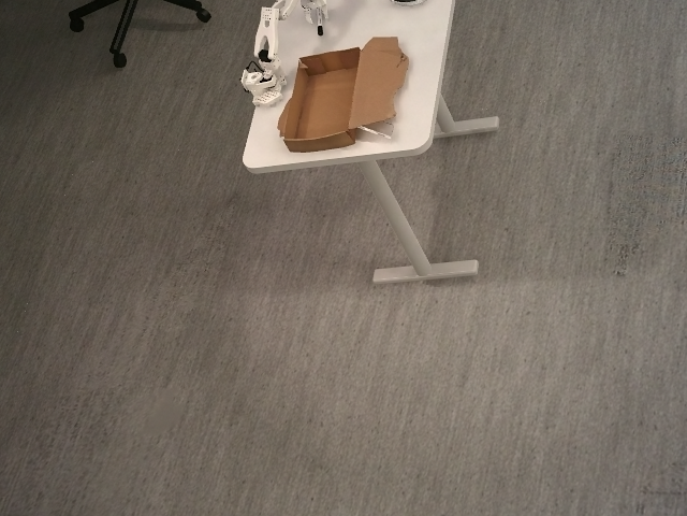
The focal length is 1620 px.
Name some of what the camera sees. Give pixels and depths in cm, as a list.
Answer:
- brown cardboard box (330, 110): 449.8 cm

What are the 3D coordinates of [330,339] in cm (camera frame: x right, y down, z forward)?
(-4.1, 24.9, 498.3)

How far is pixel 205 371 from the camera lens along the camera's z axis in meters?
5.088

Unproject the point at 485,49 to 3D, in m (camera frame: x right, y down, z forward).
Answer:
(0.486, -0.710, 5.534)

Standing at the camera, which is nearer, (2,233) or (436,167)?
(436,167)

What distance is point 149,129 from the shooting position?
19.442 feet

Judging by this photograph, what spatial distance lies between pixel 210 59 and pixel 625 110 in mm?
1688

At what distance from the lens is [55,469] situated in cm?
506.4

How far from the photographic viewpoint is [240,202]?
550.8 cm

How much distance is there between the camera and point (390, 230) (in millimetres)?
5174

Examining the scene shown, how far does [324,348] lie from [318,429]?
293 mm

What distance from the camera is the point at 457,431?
4595 mm

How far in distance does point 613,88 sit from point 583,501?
4.943 ft

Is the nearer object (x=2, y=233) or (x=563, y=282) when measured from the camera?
(x=563, y=282)

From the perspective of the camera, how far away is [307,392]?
4.884m

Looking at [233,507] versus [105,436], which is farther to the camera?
[105,436]

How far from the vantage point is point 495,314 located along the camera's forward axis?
4807mm

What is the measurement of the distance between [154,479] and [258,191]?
112.3 cm
